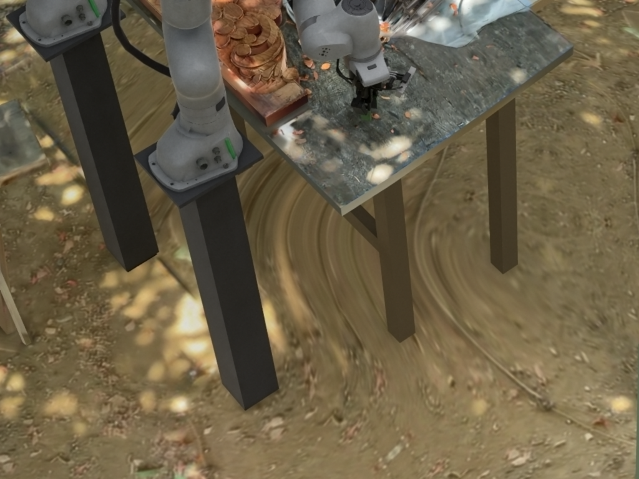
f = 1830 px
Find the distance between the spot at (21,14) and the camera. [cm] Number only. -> 462
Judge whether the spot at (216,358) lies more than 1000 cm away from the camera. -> No
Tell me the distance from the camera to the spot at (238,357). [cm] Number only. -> 480
